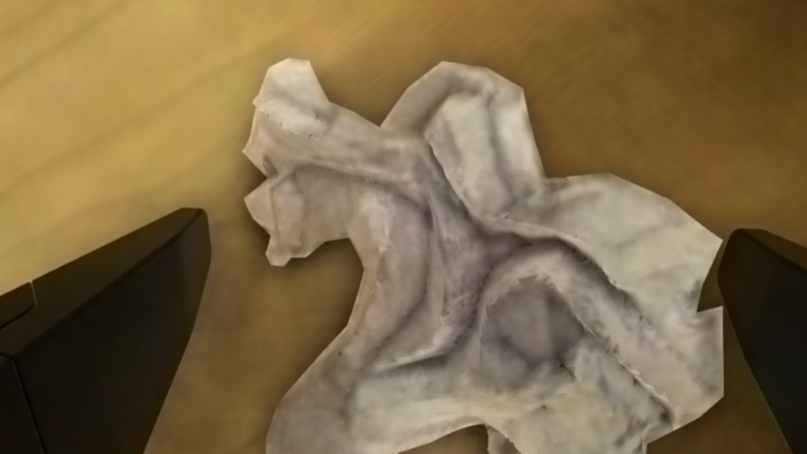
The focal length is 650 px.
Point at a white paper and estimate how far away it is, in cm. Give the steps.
Position in the image: (429, 194)
Edges: (325, 348), (722, 345)
Size in pixels = √((722 − 325)² + (348 − 345)²) = 397 px
True size ≈ 6.2 cm
Distance = focal length × true size ÷ size in pixels = 650 × 6.2 ÷ 397 = 10.2 cm
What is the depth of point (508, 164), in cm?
10.4
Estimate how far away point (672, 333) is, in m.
0.098
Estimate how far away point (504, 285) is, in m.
0.102
